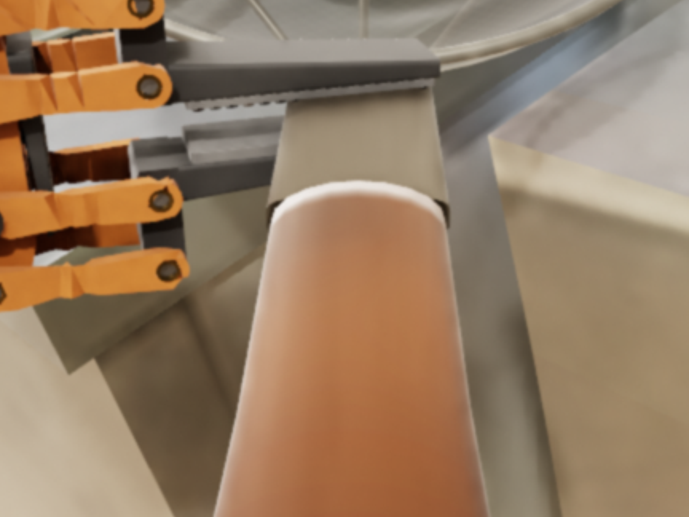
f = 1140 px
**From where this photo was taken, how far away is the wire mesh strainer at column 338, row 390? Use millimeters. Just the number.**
159

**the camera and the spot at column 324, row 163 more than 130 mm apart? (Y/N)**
Y

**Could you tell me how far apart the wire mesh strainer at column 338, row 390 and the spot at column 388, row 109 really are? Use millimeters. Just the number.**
126

